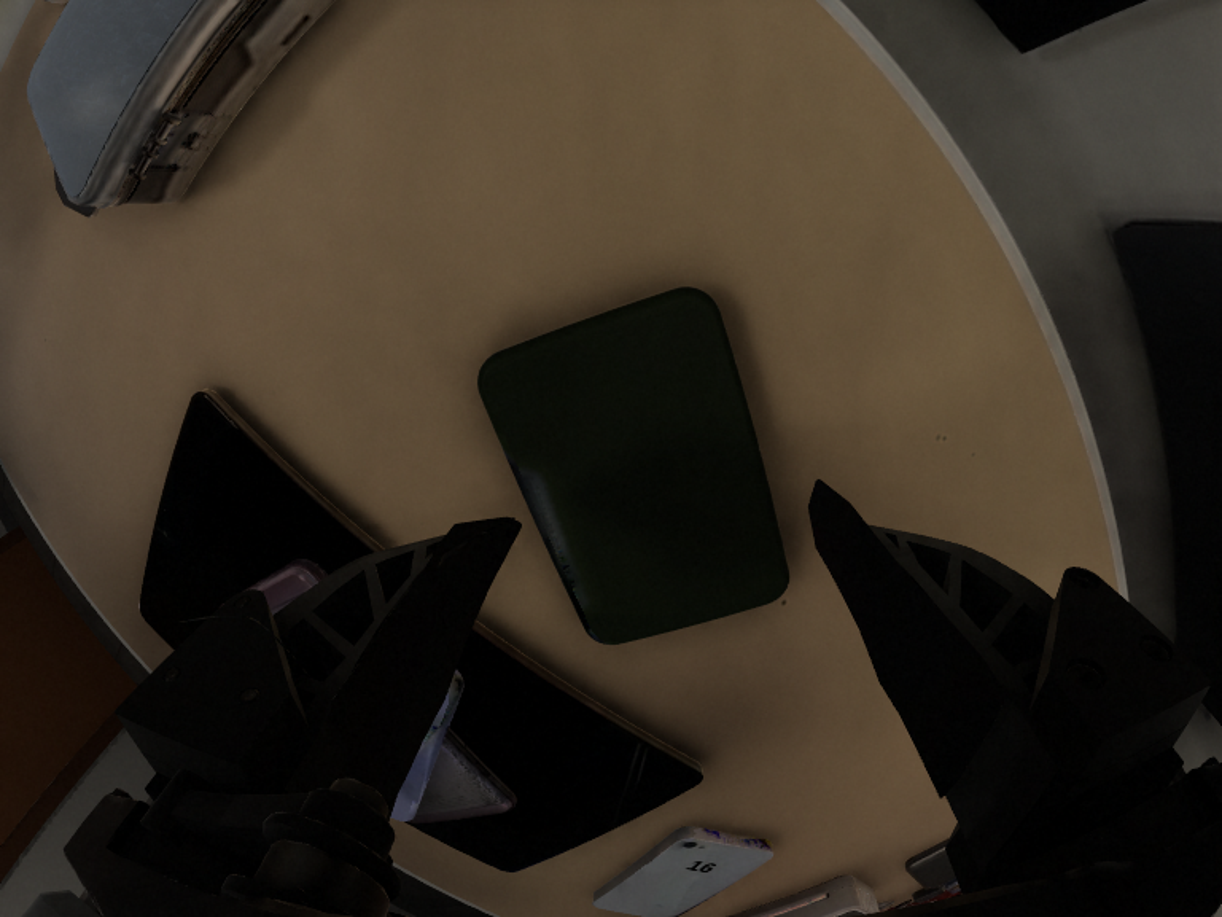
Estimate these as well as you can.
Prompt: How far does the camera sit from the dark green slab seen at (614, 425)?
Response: 14 cm

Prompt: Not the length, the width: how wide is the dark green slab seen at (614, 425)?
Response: 6 cm

